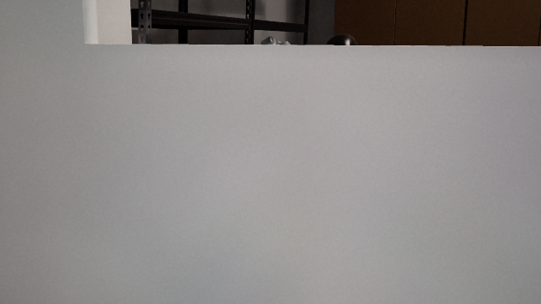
camera proximity the black metal shelf rack located at (149,16) vs the surface at (406,7) = black metal shelf rack located at (149,16)
the surface at (352,6) vs the surface at (197,19) farther = surface at (352,6)
the surface at (407,40) z-depth (m) = 3.5
the surface at (428,18) camera distance (m) = 3.5
the surface at (435,30) distance from viewpoint (m) = 3.4
the surface at (304,36) distance from lens (m) = 3.5
